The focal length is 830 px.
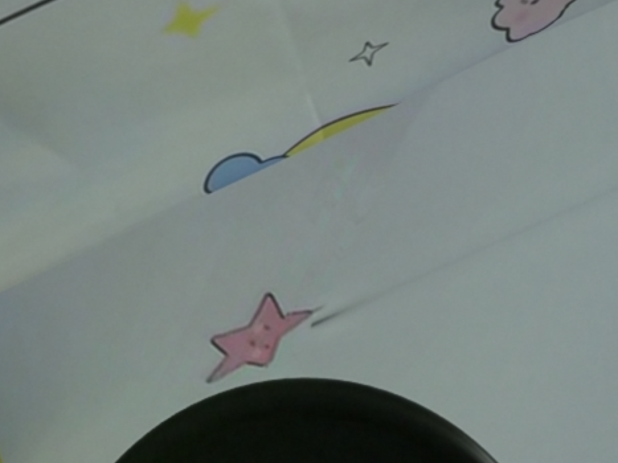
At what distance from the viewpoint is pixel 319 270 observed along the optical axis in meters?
0.729

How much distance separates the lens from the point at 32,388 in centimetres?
71.0

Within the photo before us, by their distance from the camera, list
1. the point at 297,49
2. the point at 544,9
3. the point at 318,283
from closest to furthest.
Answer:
the point at 297,49, the point at 544,9, the point at 318,283

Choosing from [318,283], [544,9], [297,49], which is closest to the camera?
[297,49]

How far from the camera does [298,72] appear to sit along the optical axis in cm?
54.5

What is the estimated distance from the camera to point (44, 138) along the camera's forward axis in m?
0.474

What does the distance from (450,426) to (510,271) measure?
2.005ft

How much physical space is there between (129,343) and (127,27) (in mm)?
362

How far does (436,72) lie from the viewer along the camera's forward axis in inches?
24.06

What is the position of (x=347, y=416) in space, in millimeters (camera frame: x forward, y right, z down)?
(125, 6, 28)

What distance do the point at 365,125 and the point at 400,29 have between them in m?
0.215

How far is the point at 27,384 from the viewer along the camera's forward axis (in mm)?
711

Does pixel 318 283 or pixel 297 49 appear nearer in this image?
pixel 297 49

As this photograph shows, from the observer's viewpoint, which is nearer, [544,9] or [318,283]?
[544,9]

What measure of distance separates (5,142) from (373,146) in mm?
378

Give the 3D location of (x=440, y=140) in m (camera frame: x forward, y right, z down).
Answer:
(0.760, 0.120, -0.083)

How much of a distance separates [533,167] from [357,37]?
0.279m

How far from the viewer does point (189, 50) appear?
18.28 inches

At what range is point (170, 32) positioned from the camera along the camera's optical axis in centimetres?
44.2

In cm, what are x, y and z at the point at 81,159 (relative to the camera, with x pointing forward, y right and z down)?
(51.0, -14.0, -4.4)

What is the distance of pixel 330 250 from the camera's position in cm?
73.4

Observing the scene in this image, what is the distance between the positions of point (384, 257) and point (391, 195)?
0.193ft
